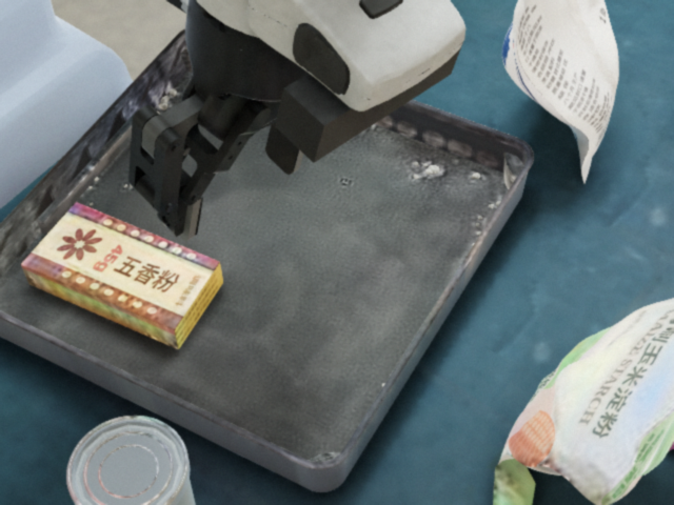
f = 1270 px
**Question:** How far apart are the point at x=659, y=227 and the point at x=348, y=379 in real space, point to point? Measure in cm. Leave out the unit.
**Answer:** 23.5

**Question:** distance from camera to the point at x=527, y=284? Measure in cm. Leave out the unit.
**Answer:** 80.5

**Question:** Could you figure out which of the point at x=443, y=397 and the point at x=415, y=16 is farther away?
**Answer:** point at x=443, y=397

**Question:** How far away does the point at x=348, y=379 sit from the point where this was shot? Measure in cm. Leave out the unit.
**Answer:** 75.8

**Question:** What's the depth of the point at x=461, y=255 in this frame? Measure in cm. Leave out the unit.
**Answer:** 81.3

**Question:** What's the range from the camera to the point at x=232, y=446? Measure in cm. Leave out the unit.
**Answer:** 72.8

